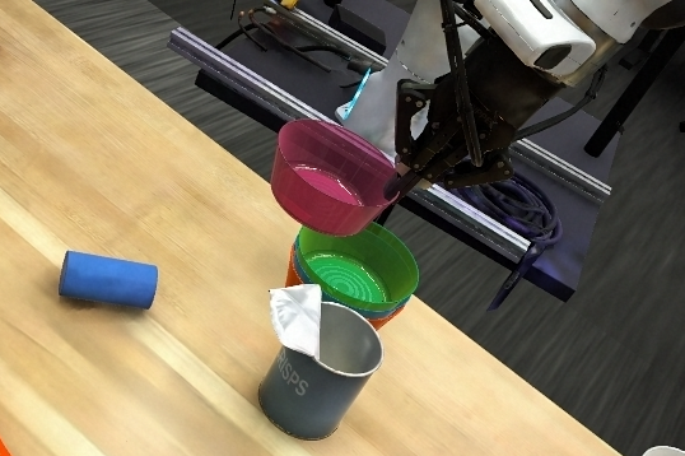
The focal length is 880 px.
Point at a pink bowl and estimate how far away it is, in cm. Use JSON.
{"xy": [348, 178], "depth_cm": 83.2}
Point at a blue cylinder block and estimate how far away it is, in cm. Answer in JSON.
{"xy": [87, 285], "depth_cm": 72.5}
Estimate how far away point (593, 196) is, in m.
1.37
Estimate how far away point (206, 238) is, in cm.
86.4
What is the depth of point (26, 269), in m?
0.75
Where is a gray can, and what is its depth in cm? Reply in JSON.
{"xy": [324, 381], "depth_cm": 67.8}
